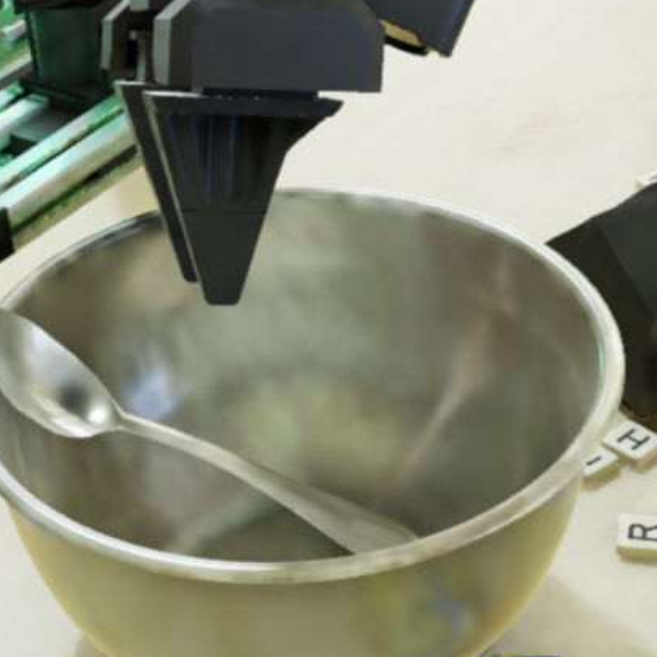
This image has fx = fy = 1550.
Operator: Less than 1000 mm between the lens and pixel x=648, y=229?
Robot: Yes
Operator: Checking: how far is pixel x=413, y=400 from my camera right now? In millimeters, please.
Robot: 617 mm
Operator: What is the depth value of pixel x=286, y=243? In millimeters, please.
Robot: 607 mm
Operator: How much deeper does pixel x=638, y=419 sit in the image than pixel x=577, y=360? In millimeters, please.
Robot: 126 mm
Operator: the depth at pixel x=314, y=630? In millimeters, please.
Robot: 448 mm
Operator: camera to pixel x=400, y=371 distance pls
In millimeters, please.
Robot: 618 mm
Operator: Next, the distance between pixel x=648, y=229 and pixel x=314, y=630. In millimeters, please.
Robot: 283 mm
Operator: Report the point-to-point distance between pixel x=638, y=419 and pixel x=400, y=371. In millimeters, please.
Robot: 112 mm
